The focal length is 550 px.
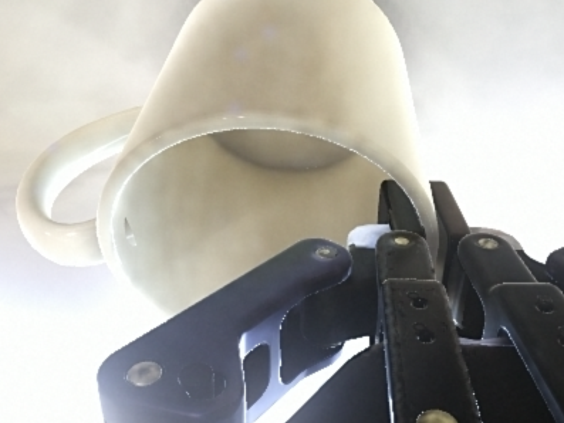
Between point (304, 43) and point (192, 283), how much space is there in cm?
8.6

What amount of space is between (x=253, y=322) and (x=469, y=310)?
0.182ft

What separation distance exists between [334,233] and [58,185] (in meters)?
0.097

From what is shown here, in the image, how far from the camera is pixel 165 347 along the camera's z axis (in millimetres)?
94

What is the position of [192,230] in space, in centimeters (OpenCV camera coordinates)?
(-3.1, 0.6, 19.6)

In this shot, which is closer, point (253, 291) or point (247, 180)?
point (253, 291)

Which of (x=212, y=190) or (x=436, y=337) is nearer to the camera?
(x=436, y=337)

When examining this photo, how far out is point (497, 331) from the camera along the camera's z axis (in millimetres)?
101

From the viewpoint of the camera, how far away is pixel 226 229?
0.208m

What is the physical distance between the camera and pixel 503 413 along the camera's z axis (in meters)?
0.082

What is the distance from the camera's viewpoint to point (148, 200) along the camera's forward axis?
0.580ft

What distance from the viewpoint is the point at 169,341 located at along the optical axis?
3.73 inches

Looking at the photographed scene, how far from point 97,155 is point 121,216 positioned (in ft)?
0.168

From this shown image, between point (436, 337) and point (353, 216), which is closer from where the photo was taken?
point (436, 337)

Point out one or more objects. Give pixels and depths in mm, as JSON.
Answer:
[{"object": "white mug", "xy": [201, 182], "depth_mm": 213}]

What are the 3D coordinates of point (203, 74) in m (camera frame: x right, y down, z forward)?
(-0.019, -0.034, 0.137)

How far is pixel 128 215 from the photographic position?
0.161 m

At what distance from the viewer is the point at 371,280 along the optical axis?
0.397ft
